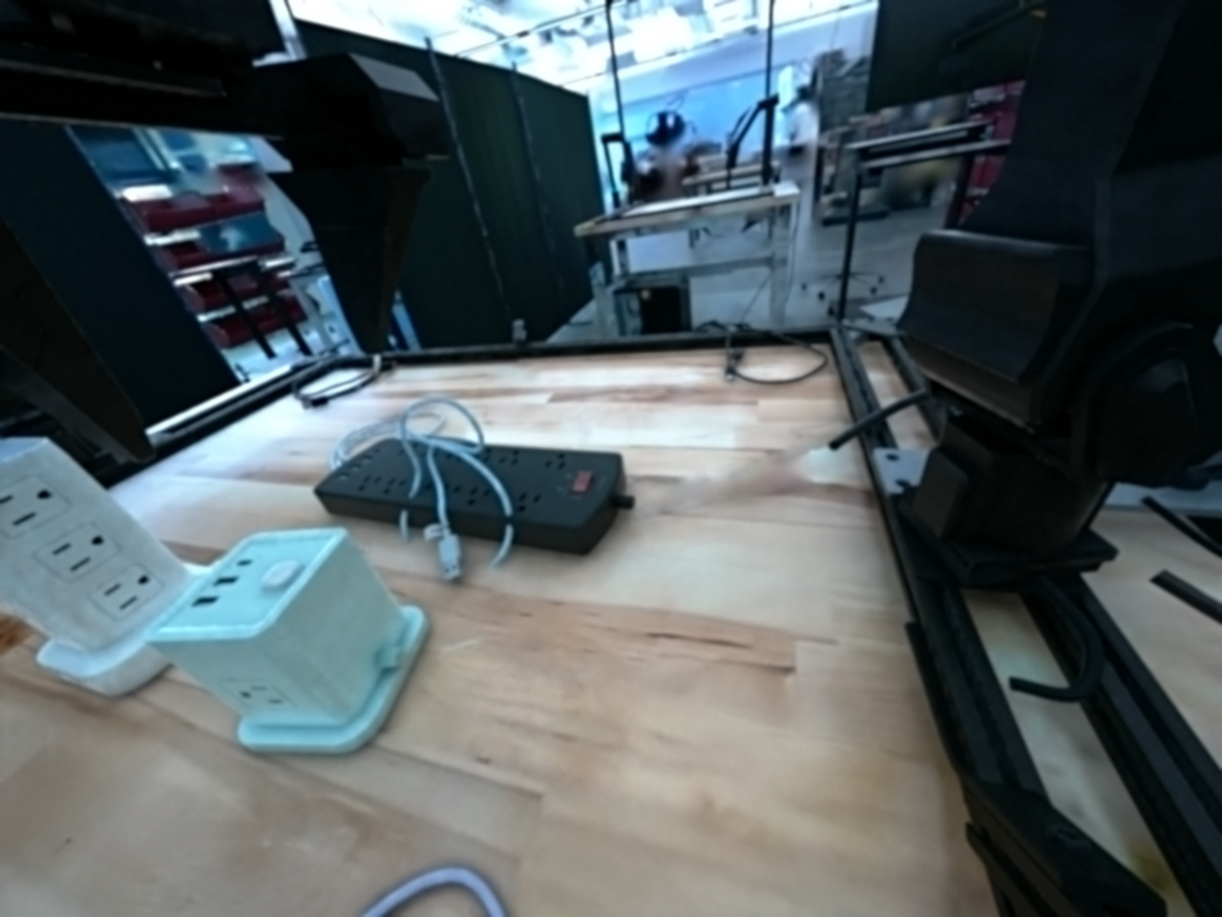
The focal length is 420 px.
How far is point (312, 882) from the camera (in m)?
0.176
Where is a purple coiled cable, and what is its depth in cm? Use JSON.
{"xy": [491, 906], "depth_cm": 15.8}
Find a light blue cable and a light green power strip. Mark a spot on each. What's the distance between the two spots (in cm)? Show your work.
Light blue cable: at (448, 556), depth ≈ 30.2 cm
Light green power strip: at (279, 645), depth ≈ 18.3 cm
Gap in the image plane ≈ 2.9 cm
Depth gap = 30.2 − 18.3 = 11.9 cm
Distance = √(gap in the image plane² + depth gap²) = √(2.9² + 11.9²) = 12.2 cm
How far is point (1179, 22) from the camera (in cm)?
10.5
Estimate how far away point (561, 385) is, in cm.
57.0
